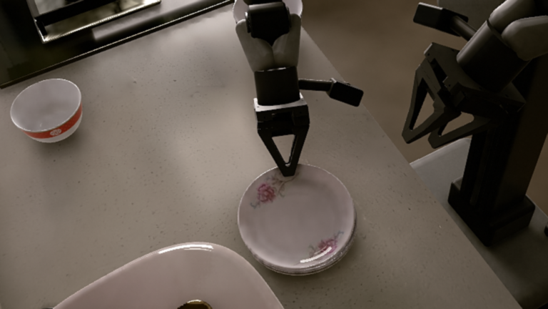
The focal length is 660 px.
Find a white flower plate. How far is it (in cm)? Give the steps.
Position in the image: (298, 222)
Edge pixels: (238, 225), (354, 209)
Apparent span = sqrt((354 - 238)^2 + (225 - 209)^2) = 117 px
True span ≈ 15.2 cm
Distance from the camera = focal length * true span / apparent span = 660 * 15.2 / 117 = 85.7 cm
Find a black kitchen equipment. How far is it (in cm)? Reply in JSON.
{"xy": [67, 10], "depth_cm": 113.7}
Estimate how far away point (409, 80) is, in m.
2.163
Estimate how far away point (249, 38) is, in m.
0.850
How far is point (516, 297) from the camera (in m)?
1.467
